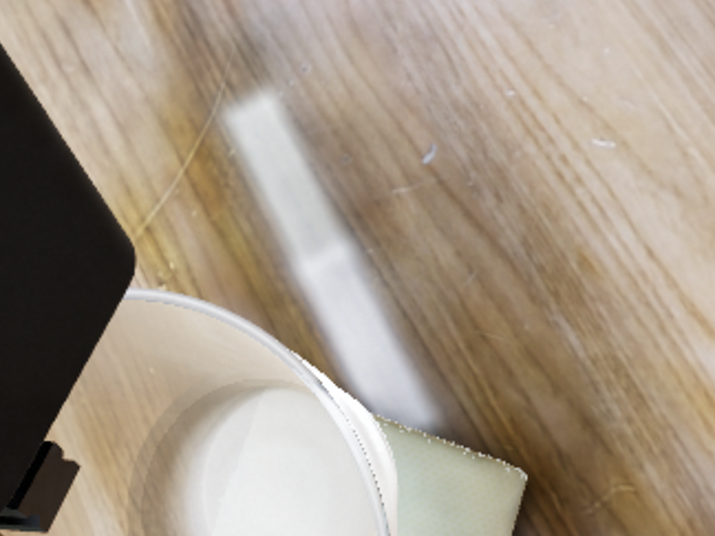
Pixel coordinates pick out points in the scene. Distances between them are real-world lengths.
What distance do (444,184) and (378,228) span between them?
1.28 inches

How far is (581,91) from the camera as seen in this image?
30.5 cm

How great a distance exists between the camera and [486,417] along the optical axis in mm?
300

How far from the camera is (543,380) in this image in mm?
297

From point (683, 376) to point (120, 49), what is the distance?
0.277 meters

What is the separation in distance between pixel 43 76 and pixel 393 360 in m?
0.209

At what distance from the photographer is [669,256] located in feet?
0.953

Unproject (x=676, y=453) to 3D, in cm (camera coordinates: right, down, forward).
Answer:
(11.7, 6.7, 28.3)

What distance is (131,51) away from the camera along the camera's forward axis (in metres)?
0.355

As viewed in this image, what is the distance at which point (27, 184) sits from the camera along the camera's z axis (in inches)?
3.10

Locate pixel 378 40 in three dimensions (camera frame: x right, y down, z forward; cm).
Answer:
(1.0, -9.8, 32.8)

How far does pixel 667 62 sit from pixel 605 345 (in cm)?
11.5

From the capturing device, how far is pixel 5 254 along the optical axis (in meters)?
0.076

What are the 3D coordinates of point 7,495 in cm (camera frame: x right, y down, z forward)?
(-3.2, 2.1, 7.7)

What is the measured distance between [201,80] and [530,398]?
0.195 meters

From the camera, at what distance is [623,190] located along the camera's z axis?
0.975 ft

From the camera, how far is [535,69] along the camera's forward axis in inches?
12.24
